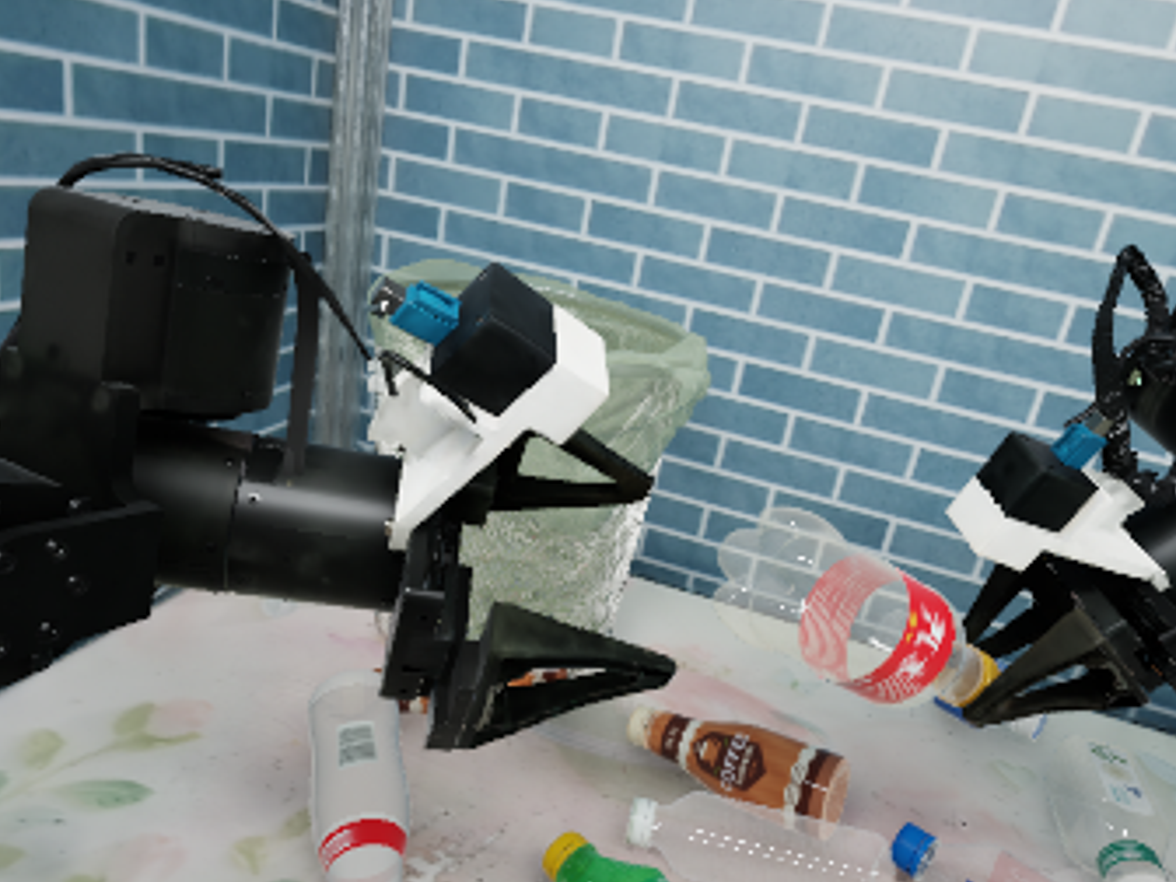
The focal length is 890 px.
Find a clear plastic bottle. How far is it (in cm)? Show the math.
Position in the image: (862, 638)
Edges: (819, 678), (880, 556)
Span in pixels = sqrt((880 - 819)^2 + (678 - 556)^2) = 136 px
Physical span: about 5.8 cm
Depth = focal length * physical span / span in pixels = 890 * 5.8 / 136 = 38.0 cm
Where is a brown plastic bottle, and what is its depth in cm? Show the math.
Position in the image: (691, 747)
Edges: (644, 737), (846, 787)
Span in pixels = sqrt((846 - 644)^2 + (787 - 737)^2) = 208 px
Physical span: about 14.8 cm
Depth = focal length * physical span / span in pixels = 890 * 14.8 / 208 = 63.3 cm
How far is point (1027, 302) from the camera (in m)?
0.806
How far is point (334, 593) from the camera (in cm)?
30.5
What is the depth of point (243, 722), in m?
0.625
